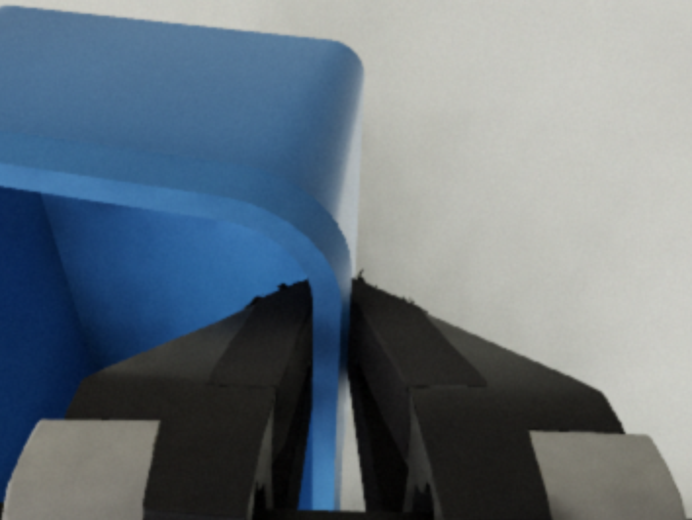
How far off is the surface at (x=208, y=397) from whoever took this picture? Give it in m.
0.089 m

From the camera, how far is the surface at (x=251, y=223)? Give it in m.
0.118 m

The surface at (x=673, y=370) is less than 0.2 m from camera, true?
no

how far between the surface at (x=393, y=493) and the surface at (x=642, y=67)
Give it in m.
0.204 m

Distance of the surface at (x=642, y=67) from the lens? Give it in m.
0.266 m

